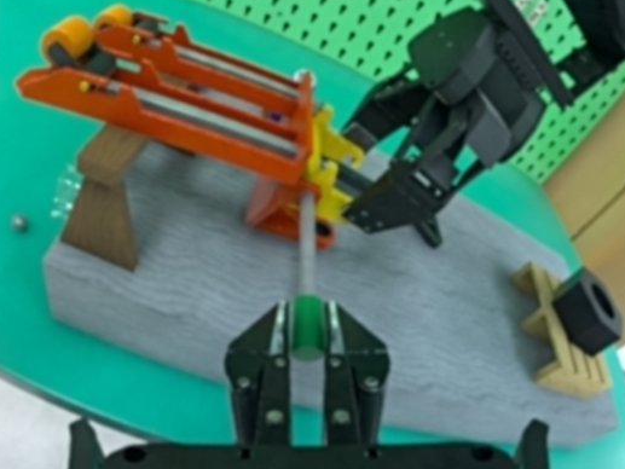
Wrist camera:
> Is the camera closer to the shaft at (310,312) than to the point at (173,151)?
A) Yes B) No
A
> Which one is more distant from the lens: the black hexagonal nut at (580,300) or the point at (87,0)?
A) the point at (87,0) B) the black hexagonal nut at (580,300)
A
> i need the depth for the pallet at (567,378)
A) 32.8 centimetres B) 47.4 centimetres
A
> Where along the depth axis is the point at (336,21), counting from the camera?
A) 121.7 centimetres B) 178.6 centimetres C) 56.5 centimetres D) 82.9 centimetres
D
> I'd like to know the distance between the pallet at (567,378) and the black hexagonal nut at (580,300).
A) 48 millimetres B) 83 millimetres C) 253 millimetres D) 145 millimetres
B
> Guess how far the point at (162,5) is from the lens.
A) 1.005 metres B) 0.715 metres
B
